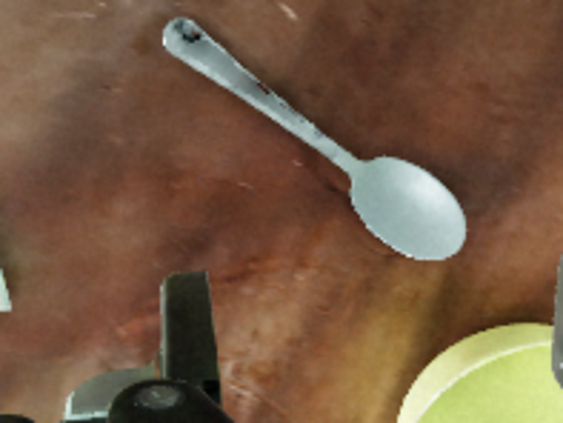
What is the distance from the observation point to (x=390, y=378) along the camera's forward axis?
0.448 metres

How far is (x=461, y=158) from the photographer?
0.425 m

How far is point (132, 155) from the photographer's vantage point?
16.13 inches

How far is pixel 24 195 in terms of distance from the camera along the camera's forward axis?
409mm

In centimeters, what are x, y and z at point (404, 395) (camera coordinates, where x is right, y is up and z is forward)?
(4.9, -7.5, 45.1)

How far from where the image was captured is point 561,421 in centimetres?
45.8

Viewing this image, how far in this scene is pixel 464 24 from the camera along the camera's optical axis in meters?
0.411

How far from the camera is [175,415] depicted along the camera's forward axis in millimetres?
118

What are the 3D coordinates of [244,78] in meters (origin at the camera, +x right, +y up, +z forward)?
(-0.014, 0.048, 0.402)

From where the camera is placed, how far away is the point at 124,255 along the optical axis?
1.379 ft

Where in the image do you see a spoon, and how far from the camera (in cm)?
(375, 192), 42.2 cm
